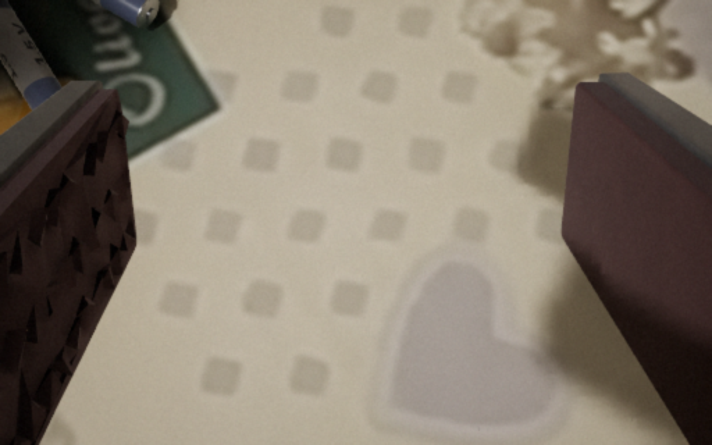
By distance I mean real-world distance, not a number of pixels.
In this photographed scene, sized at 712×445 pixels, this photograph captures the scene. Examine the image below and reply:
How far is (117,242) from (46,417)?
1.05 inches

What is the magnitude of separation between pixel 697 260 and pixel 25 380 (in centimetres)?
5.2

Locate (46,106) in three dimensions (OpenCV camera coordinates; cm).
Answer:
(-3.1, -1.2, 8.3)

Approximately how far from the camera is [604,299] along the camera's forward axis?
0.085 m

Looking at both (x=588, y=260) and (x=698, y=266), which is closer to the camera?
(x=698, y=266)

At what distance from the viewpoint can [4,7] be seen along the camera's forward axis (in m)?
0.232

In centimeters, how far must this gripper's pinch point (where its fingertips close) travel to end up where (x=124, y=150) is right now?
2.6

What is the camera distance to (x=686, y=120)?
0.254 ft

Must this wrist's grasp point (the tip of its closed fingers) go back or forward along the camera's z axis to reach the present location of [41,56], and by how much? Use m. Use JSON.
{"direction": "forward", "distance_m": 0.134}

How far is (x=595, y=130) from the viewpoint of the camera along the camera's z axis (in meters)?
0.087

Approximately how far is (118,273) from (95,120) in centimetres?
1.7

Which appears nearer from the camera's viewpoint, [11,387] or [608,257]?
[11,387]

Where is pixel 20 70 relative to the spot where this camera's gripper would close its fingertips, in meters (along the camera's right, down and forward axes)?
(-0.091, -0.035, 0.129)

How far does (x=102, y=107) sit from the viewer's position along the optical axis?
3.40 inches

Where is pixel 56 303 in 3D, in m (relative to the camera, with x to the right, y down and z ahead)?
(-0.025, 0.007, 0.070)

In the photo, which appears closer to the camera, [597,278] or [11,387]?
[11,387]

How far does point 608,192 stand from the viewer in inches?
3.29

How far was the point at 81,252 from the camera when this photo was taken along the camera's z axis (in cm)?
7.5

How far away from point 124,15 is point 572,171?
174 millimetres

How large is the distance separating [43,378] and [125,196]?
1.14 inches

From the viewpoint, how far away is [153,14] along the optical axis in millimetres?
237

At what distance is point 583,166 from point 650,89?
0.035 feet

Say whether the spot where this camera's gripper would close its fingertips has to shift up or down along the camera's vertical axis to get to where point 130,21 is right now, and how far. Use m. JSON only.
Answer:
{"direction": "up", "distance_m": 0.050}

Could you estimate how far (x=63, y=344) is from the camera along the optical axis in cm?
7.2

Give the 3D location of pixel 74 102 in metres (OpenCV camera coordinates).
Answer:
(-0.029, -0.012, 0.085)
